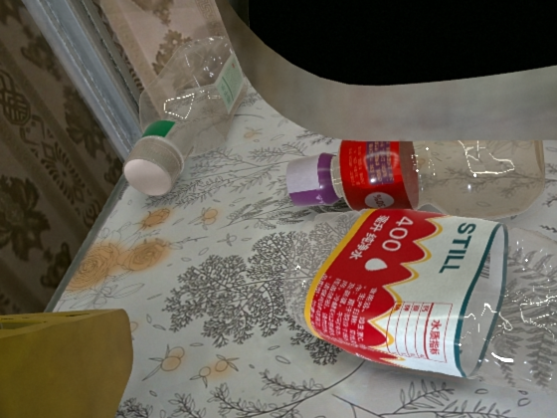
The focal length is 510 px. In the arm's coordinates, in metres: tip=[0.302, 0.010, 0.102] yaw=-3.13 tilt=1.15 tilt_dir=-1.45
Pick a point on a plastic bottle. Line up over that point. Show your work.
Plastic bottle: pixel (416, 281)
Going straight down, the gripper lands: below the picture
Offset right in the picture ~ 0.016 m
Offset up in the picture ~ 0.076 m
Picture right, in the arm's axes = (cos(yaw), sin(yaw)) = (cos(-3.13), sin(-3.13)) = (-1.000, -0.012)
Picture up, in the arm's axes = (-sin(yaw), cos(yaw)) = (0.012, -1.000)
Move = offset right * picture right + offset up * picture up = 0.016 * (-1.000, -0.012) + 0.076 * (0.012, -1.000) = (-0.015, -0.076) m
Target = tip + move = (0.302, 0.010) + (-0.015, -0.076) = (0.287, -0.066) m
Distance to move = sqrt((-0.015)**2 + (-0.076)**2) = 0.077 m
Lined up already (within 0.02 m)? 0.077 >= 0.02, so no
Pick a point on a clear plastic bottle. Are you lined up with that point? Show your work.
Clear plastic bottle: pixel (196, 116)
Going straight down, the gripper lands: below the picture
Offset right in the picture ~ -0.123 m
Offset up in the picture ~ 0.278 m
Picture right, in the arm's axes = (cos(yaw), sin(yaw)) = (cos(-3.13), sin(-3.13)) = (-1.000, -0.012)
Picture up, in the arm's axes = (-sin(yaw), cos(yaw)) = (0.012, -1.000)
Move = offset right * picture right + offset up * picture up = -0.123 * (-1.000, -0.012) + 0.278 * (0.012, -1.000) = (0.126, -0.277) m
Target = tip + move = (0.302, 0.010) + (0.126, -0.277) = (0.428, -0.267) m
Distance to move = sqrt(0.126**2 + (-0.277)**2) = 0.304 m
Lined up (within 0.02 m)? 0.304 >= 0.02, so no
